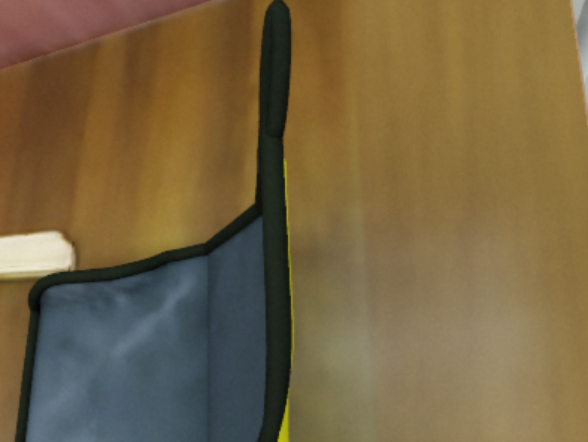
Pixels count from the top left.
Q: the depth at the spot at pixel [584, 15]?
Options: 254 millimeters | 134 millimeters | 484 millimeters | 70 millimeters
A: 484 millimeters
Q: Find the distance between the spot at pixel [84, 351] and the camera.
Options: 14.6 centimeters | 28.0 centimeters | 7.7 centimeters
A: 28.0 centimeters
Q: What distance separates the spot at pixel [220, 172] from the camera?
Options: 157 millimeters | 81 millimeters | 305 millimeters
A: 305 millimeters
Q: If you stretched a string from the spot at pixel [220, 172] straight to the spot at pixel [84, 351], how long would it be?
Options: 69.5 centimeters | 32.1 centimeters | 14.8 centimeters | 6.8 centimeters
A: 14.8 centimeters
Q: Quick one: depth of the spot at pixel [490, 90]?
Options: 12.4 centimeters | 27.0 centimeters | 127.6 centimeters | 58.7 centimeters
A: 27.0 centimeters
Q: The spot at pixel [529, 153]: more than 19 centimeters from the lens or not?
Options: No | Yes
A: Yes
